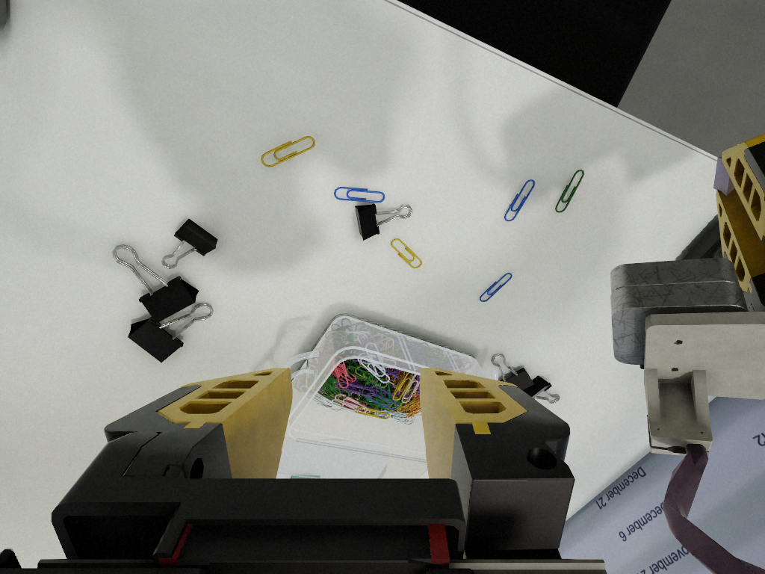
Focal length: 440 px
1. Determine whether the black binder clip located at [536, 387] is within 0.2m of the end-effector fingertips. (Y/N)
N
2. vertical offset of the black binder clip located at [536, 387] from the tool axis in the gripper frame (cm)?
It's 14.4cm down.
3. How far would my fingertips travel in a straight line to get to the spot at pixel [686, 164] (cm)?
approx 27.0cm
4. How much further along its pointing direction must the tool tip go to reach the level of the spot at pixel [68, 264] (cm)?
9.5cm ahead.
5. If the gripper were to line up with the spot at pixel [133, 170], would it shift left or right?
Left, judging by the image.
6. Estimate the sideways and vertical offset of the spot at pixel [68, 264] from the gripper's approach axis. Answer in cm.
It's 16.6cm left and 1.1cm up in the gripper's frame.
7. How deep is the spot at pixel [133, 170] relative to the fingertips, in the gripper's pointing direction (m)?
Looks like 0.091m.
